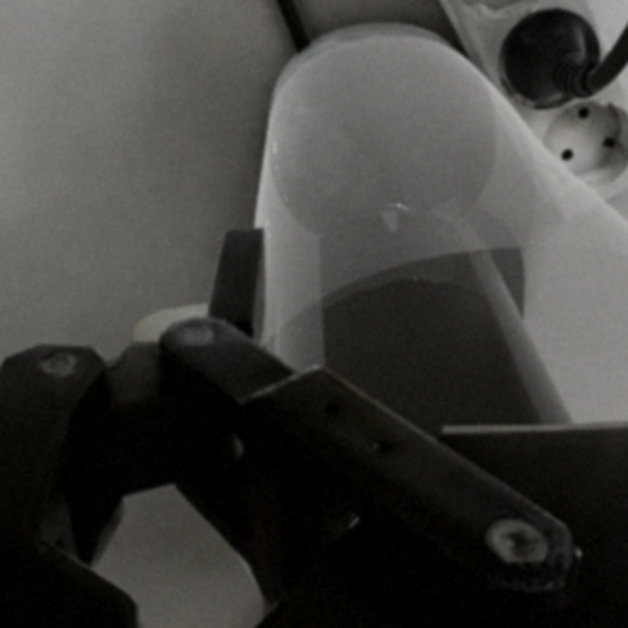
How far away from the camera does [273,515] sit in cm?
10.3

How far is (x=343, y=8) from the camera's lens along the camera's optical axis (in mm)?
330

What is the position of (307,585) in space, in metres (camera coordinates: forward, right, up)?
(0.082, -0.001, -0.027)

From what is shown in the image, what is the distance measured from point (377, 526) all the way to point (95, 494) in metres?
0.05

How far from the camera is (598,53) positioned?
0.30 metres

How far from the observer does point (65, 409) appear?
10.3 centimetres

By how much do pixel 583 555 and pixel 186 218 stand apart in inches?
12.34

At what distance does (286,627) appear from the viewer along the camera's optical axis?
78 mm

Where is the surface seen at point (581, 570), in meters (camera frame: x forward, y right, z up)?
(0.081, 0.027, -0.025)

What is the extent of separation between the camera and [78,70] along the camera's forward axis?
13.44 inches

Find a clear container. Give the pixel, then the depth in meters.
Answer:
[413,137], 0.186 meters

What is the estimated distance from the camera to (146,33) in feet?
1.09

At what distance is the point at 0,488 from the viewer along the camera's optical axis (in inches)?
3.58

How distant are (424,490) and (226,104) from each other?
29.3 centimetres
